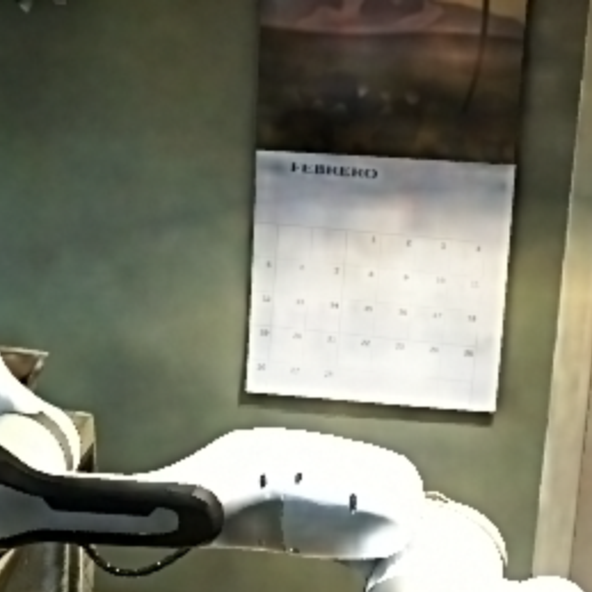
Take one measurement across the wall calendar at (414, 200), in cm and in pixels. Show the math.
Real size ≈ 30.3 cm
Edges: (253, 192), (511, 206)
Size in the image = √((511 - 253)² + (206 - 192)²) = 258 px
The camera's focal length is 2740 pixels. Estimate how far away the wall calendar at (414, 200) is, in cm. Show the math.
Depth = focal length · real size / size in the image = 2740 · 30.3 / 258 = 321.8 cm
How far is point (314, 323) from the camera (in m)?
3.304
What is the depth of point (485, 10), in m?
3.110
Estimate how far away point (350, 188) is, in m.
3.228
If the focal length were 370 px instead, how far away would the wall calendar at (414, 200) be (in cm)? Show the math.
Depth = focal length · real size / size in the image = 370 · 30.3 / 258 = 43.5 cm
